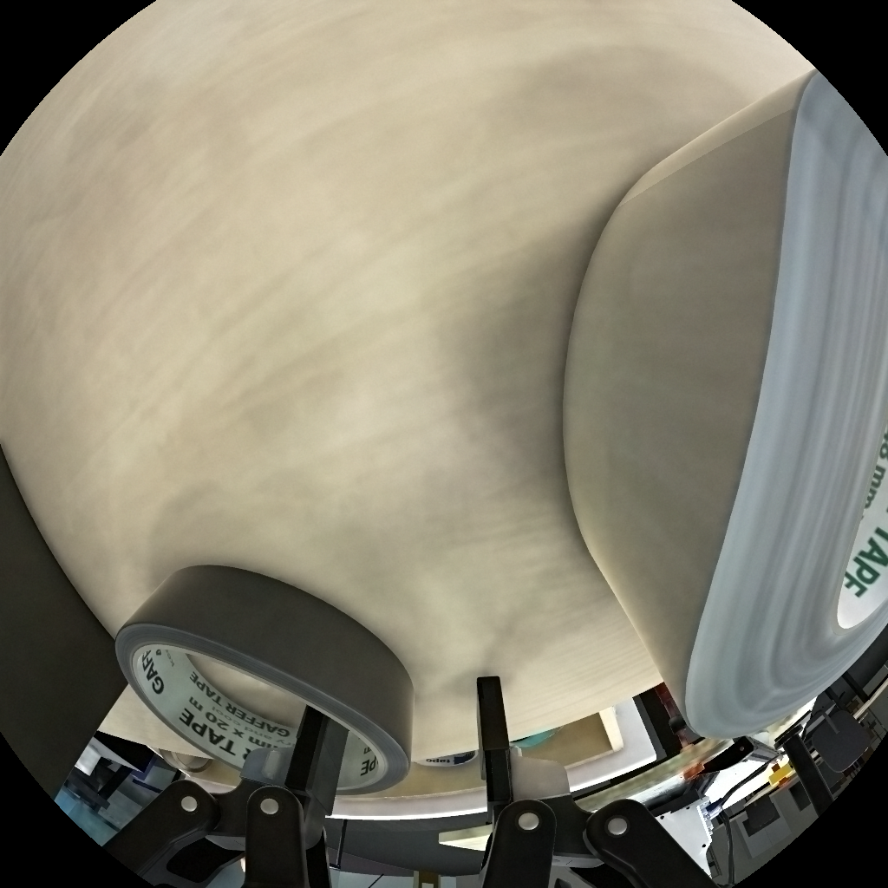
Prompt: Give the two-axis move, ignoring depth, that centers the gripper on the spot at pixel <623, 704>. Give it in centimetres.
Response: right by 21 cm, down by 27 cm

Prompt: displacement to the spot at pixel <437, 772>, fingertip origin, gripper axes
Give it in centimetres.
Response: right by 0 cm, down by 35 cm, forward by 12 cm

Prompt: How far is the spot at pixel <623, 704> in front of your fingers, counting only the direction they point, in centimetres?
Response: about 14 cm

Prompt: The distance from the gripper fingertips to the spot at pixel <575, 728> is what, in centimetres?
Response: about 34 cm

